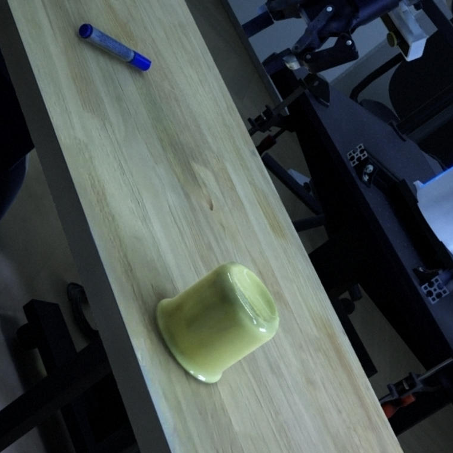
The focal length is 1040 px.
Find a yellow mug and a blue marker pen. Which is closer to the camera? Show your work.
Yellow mug: at (230, 291), depth ≈ 97.2 cm
Blue marker pen: at (89, 34), depth ≈ 126.8 cm
Comparison: 97.2 < 126.8
Closer: yellow mug
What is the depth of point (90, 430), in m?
1.856
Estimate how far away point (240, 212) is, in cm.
136.0
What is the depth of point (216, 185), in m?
1.348
